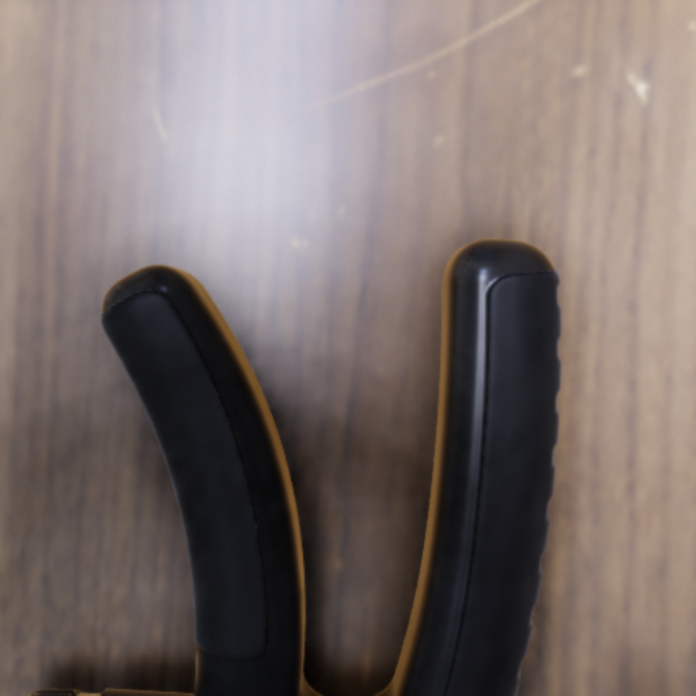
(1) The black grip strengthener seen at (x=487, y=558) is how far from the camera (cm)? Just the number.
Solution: 13.7
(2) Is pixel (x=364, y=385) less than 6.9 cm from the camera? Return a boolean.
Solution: False
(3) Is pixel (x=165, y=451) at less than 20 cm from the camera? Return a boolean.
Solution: True
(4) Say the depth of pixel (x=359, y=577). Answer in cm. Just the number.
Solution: 15.9
